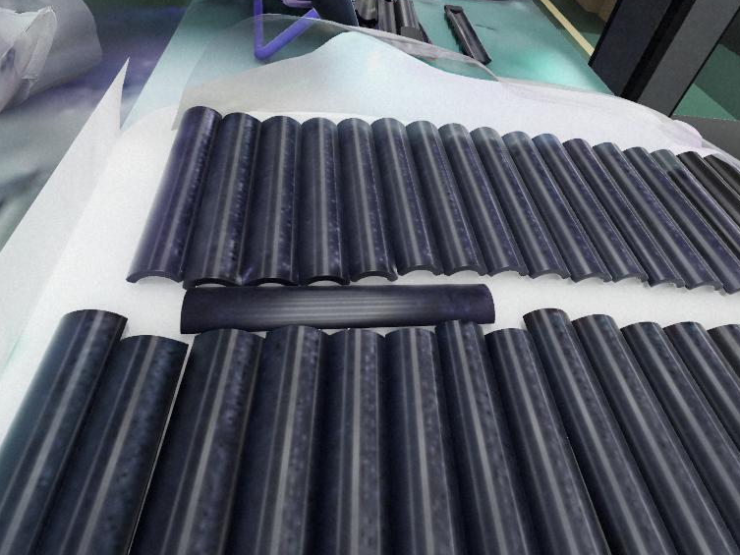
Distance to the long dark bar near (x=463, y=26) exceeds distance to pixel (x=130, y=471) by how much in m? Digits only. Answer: 0.286
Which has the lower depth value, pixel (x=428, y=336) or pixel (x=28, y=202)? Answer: pixel (x=428, y=336)
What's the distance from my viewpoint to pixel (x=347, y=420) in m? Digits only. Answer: 0.157
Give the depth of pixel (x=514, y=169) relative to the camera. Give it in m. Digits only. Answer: 0.267
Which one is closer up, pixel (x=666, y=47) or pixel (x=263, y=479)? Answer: pixel (x=263, y=479)
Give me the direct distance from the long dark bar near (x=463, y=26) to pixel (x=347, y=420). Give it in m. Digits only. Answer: 0.422
